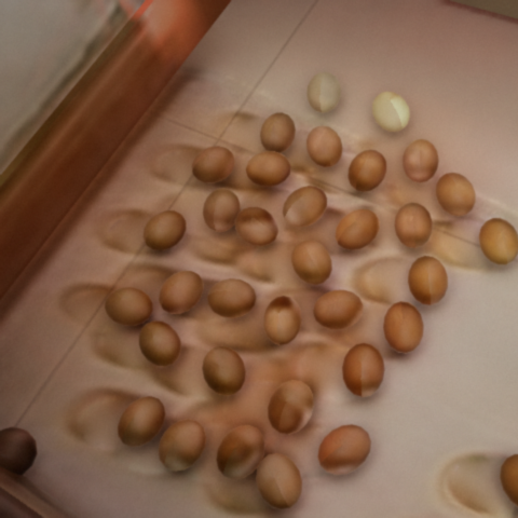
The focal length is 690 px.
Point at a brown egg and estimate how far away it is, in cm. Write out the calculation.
Pixel: (370, 371)
Opposite edges: (358, 395), (368, 343)
Span in the image = sqrt((368 - 358)**2 + (395 - 343)**2) = 53 px
Real span ~ 5.3 cm
Distance = focal length * real span / span in the image = 690 * 5.3 / 53 = 69.0 cm
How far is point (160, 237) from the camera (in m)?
0.776
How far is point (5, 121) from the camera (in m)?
0.726
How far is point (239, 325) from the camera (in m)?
0.757
